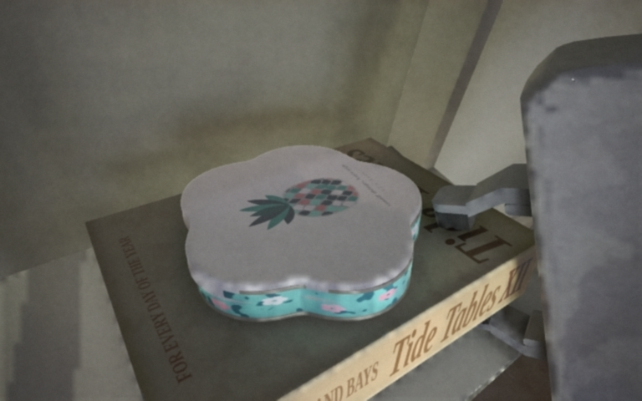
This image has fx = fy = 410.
camera to the surface at (127, 182) distance pls
About 29.3 cm.
How far away from the viewer does the surface at (622, 312) sit?
About 16.1 cm.
Depth-wise, the surface at (517, 387) or the surface at (337, 328): which comes first?
The surface at (337, 328).
From the camera's point of view, is the flower-shaped box at pixel (322, 233) or the surface at (564, 383) farther away?
The surface at (564, 383).
